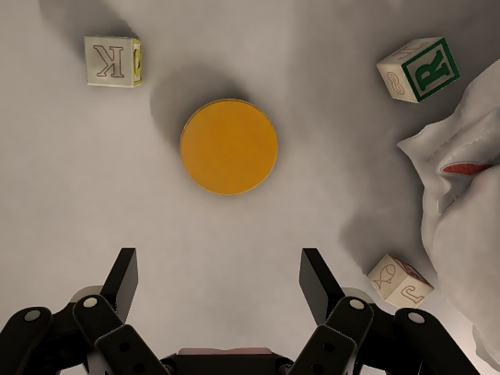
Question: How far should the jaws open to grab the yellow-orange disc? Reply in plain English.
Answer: The yellow-orange disc has a width of 71 mm.

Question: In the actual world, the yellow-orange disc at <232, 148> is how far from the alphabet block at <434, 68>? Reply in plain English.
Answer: The alphabet block at <434, 68> lies at a distance from the yellow-orange disc at <232, 148> of about 139 mm.

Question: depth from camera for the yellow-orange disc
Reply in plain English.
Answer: The photo places the yellow-orange disc at a depth of 226 mm.

